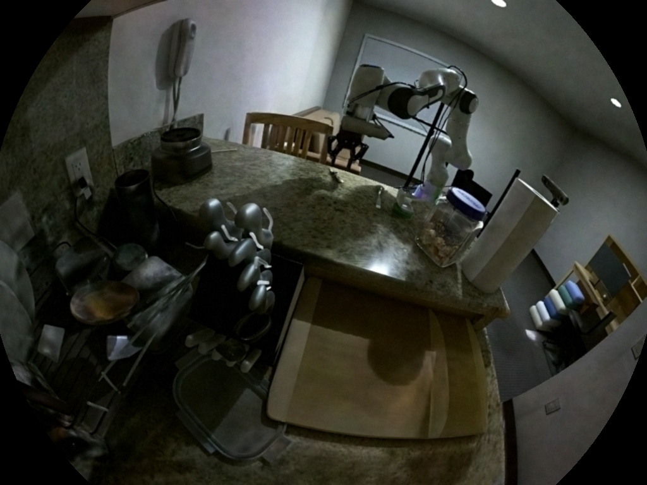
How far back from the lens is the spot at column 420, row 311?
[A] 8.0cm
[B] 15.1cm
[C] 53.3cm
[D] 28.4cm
C

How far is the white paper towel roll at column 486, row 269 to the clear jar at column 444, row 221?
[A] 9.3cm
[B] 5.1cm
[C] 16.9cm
C

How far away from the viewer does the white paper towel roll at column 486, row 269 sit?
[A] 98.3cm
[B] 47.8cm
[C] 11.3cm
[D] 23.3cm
B

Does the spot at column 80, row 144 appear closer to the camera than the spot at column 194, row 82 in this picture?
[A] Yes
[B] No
A

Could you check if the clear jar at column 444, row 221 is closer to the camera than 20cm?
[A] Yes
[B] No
B

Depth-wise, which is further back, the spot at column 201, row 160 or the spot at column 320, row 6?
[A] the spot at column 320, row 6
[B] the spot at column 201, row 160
A

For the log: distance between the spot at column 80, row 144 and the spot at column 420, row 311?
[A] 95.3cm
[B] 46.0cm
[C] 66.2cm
A

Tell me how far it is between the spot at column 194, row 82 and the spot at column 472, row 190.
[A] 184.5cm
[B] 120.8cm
A

